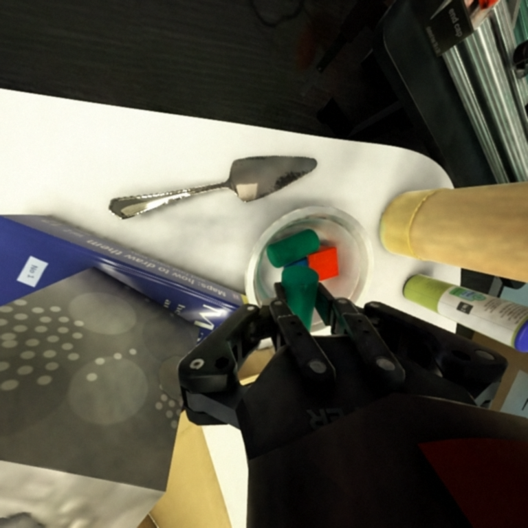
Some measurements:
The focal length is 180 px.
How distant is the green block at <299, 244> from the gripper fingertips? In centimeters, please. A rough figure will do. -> 7
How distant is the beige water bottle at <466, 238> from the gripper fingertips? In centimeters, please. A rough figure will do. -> 18
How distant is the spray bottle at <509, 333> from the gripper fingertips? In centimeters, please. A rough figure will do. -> 25
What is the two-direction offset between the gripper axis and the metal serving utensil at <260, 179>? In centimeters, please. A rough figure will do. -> left: 3; up: 11
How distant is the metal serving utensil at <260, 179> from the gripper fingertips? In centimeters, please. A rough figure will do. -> 14
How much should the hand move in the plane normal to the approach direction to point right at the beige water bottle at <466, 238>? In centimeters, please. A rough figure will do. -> right: 17; up: 4
